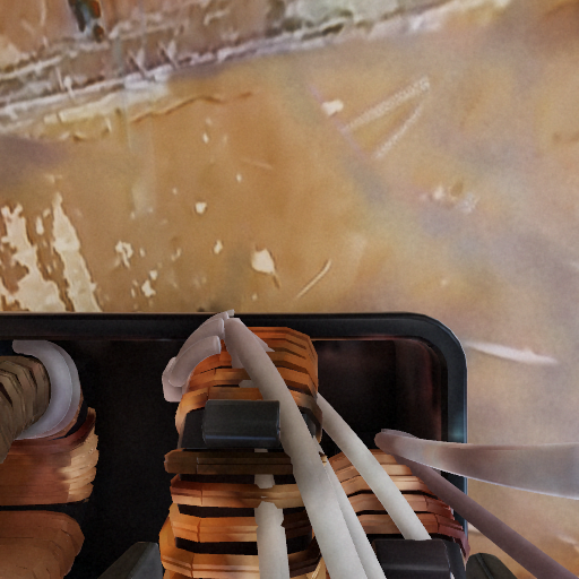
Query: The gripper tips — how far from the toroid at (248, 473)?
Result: 2.8 centimetres
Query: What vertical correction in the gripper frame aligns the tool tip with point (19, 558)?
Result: Down 7.0 centimetres
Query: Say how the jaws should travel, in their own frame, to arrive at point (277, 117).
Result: Left 2.1 centimetres, then up 10.1 centimetres, then forward 17.9 centimetres
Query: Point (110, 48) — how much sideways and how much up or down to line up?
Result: Left 11.4 centimetres, then up 13.7 centimetres
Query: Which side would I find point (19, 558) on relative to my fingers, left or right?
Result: Left
